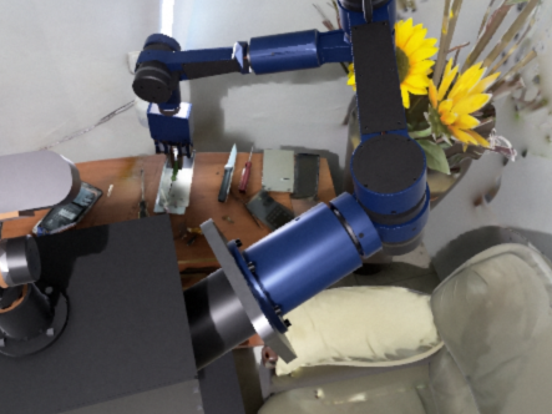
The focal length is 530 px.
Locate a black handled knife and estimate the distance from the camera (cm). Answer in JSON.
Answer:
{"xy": [224, 190], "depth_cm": 119.0}

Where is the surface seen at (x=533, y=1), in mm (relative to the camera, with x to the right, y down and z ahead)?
(554, -441, 1101)

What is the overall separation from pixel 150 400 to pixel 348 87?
1196 millimetres

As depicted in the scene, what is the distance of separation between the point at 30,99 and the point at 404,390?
119.5cm

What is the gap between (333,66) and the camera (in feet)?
4.738

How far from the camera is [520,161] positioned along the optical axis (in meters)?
1.397

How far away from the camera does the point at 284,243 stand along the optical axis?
2.020 feet

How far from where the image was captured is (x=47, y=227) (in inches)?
43.73

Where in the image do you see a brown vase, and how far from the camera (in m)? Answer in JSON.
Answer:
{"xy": [431, 87], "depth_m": 1.101}

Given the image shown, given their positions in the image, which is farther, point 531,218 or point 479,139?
point 531,218

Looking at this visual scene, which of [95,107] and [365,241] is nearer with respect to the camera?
[365,241]

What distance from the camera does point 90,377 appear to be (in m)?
0.487

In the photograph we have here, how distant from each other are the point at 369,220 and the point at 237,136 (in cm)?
103.2

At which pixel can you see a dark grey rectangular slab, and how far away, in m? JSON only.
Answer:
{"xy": [302, 186], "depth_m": 1.222}

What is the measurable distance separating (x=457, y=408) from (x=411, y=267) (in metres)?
0.785

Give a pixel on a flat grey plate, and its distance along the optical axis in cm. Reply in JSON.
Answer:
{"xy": [278, 177], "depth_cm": 123.0}

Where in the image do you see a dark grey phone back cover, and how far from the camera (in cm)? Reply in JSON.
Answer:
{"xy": [278, 212], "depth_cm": 118.1}

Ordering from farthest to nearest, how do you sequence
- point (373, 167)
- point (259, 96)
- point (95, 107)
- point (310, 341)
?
point (259, 96) → point (95, 107) → point (310, 341) → point (373, 167)

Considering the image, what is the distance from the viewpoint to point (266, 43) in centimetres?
80.8

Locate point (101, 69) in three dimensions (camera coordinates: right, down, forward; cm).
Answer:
(-41.4, -32.8, 125.6)

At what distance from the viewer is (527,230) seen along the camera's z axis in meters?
1.420

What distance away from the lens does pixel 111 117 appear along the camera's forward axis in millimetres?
1403
